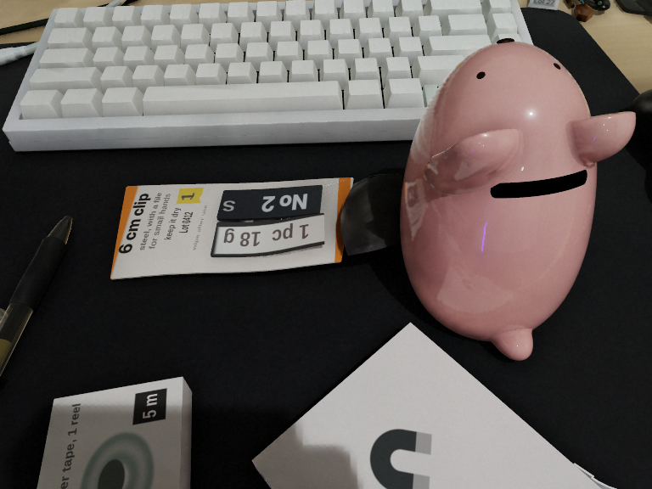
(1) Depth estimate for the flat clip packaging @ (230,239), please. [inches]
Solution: 9.5 inches
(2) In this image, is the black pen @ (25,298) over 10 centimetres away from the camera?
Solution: yes
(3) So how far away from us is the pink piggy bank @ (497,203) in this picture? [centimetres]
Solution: 16.5 centimetres
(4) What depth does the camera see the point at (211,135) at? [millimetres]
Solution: 287 millimetres
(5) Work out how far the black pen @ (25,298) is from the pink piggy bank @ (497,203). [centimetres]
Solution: 20.4 centimetres
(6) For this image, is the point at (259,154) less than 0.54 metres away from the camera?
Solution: yes
